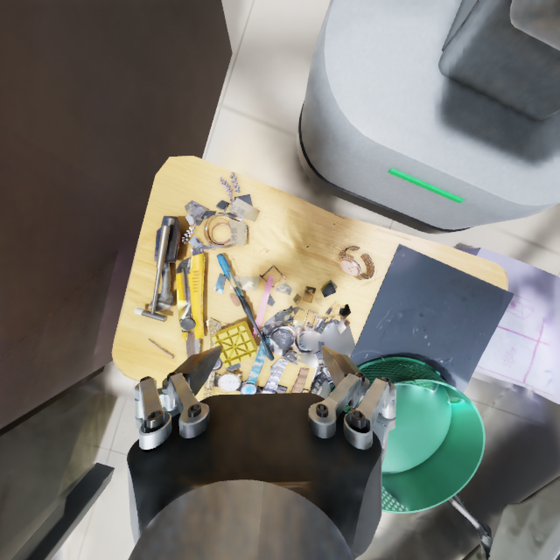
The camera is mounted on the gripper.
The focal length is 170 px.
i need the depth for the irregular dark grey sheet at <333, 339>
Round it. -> 31 cm
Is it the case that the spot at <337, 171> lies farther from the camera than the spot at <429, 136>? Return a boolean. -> true
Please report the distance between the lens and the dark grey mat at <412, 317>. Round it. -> 31 cm
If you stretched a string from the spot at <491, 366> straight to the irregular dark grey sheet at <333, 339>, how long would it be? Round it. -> 58 cm
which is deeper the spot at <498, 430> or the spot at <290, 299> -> the spot at <498, 430>
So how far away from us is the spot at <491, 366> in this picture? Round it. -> 49 cm
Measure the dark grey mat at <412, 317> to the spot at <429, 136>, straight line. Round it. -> 30 cm
